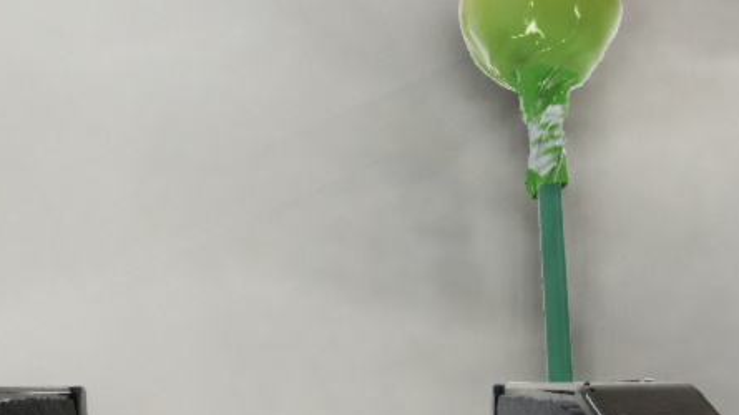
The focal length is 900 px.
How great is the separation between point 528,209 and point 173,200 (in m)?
0.059

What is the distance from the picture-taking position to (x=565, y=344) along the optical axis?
13.1 centimetres

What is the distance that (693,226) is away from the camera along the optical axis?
0.493 ft

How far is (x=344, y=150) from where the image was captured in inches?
6.14

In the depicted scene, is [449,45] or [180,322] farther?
[449,45]

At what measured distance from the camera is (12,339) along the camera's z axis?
136 mm

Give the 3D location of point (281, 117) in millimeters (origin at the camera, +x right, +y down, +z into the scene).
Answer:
(-16, -16, 159)

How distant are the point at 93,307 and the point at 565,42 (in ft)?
0.278

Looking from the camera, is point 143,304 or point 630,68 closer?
point 143,304

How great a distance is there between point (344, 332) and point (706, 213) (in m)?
0.064

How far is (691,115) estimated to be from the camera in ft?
0.532

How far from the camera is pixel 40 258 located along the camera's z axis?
0.470ft

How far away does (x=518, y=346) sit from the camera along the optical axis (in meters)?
0.138

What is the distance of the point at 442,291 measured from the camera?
14.3cm

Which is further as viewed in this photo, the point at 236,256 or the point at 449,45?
the point at 449,45

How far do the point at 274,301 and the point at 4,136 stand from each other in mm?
57

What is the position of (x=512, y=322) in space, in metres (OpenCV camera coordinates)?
(0.022, 0.018, 0.140)
